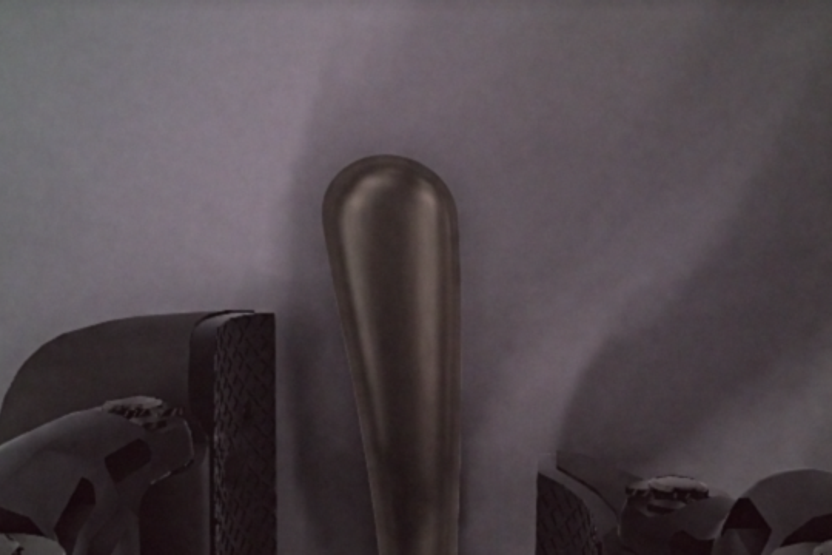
(1) For the fingers to point straight at the surface at (338, 552), how much horizontal and vertical travel is needed?
Solution: Left by 11 millimetres / down by 10 millimetres
(2) For the fingers to point straight at the surface at (338, 529), how much horizontal and vertical travel is needed?
Solution: Left by 11 millimetres / down by 6 millimetres
(3) For the fingers to point straight at the surface at (358, 518), how much horizontal and vertical travel is needed?
Solution: Left by 7 millimetres / down by 4 millimetres
(4) How far in front of the end effector tip, along its axis, is the surface at (338, 552)?
Solution: About 7 millimetres
